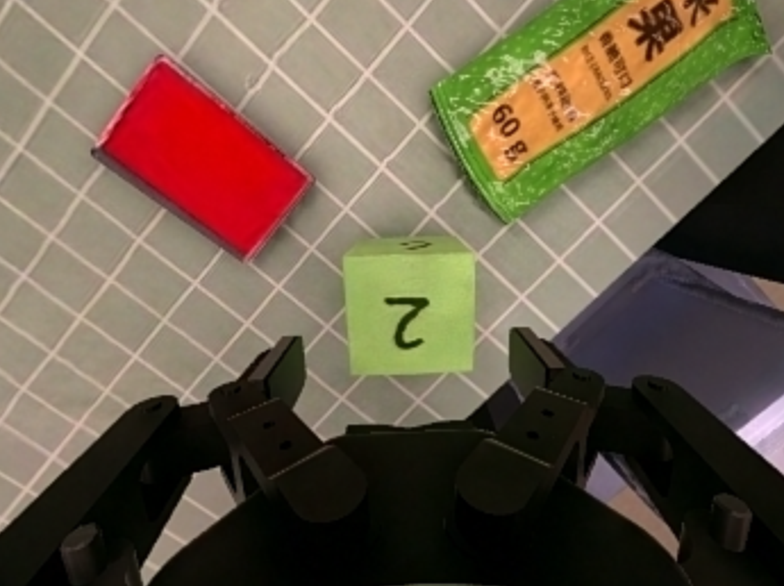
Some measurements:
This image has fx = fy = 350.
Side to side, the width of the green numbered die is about 0.071 m.
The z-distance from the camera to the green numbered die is 0.196 m.
